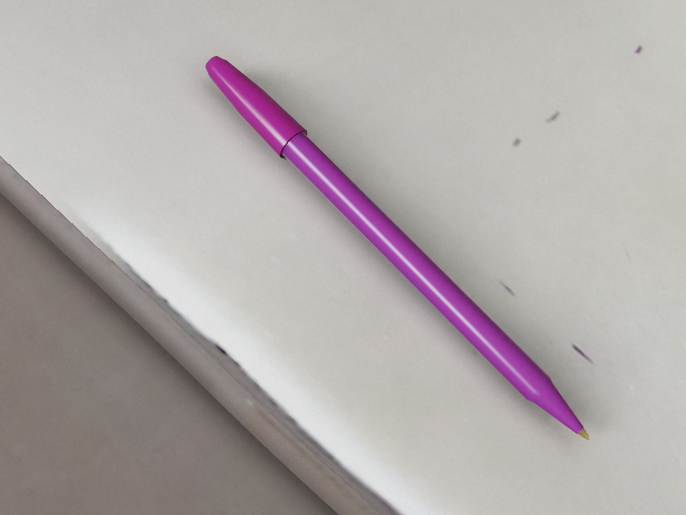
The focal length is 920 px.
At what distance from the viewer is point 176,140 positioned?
0.253m

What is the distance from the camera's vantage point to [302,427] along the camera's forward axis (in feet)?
0.687

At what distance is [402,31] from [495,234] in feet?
0.319

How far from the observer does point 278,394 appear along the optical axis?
0.697 feet

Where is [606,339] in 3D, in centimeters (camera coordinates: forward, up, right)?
(27.5, -2.4, 7.8)

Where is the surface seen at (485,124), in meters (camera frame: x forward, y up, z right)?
(0.323, 0.046, 0.050)

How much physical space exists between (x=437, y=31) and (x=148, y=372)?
19.3 cm

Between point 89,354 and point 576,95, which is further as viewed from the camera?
point 576,95

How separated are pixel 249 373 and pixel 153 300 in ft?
0.093

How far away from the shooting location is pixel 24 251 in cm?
22.3

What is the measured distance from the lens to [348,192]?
25.6 centimetres

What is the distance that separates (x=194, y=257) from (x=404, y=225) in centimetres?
6.9

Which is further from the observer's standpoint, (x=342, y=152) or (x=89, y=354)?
(x=342, y=152)

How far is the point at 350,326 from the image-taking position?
0.236 meters

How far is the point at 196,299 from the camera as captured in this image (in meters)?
0.220

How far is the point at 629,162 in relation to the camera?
34.7 cm

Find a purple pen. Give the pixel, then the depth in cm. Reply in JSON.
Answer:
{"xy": [347, 200], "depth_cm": 25.5}

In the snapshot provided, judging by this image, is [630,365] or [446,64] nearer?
[630,365]
